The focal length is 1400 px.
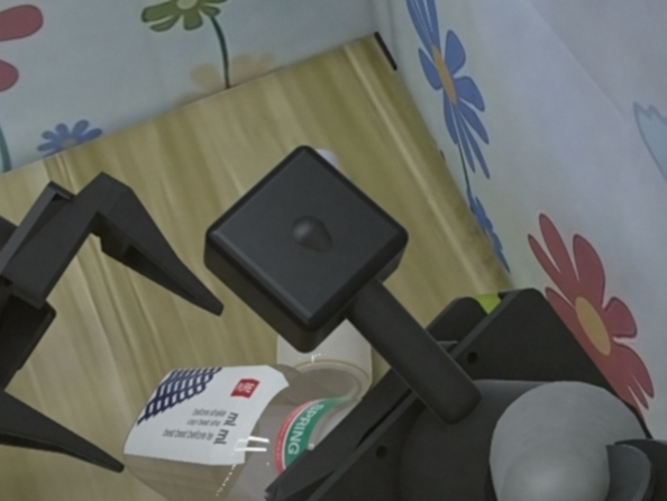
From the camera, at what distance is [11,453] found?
100.4 cm

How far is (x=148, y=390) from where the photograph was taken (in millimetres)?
1023

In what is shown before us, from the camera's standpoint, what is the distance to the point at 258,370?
53.3 cm

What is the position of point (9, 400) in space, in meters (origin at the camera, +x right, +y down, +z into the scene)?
(-0.149, 0.069, 0.636)

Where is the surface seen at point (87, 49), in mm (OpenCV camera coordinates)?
(-196, -159, 1110)

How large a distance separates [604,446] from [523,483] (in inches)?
1.11

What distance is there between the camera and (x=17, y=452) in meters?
1.004

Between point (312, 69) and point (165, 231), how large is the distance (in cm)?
20.0

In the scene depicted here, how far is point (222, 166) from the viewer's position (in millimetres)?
1143

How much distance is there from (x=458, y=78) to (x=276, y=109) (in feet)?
0.897

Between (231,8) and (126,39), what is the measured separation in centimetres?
8.9

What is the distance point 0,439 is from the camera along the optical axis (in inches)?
26.63

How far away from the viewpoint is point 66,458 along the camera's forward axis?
99.6cm

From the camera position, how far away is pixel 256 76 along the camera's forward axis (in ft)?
3.941

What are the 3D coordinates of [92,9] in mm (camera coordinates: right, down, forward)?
(-186, -186, 1080)

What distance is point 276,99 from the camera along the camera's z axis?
1180 millimetres
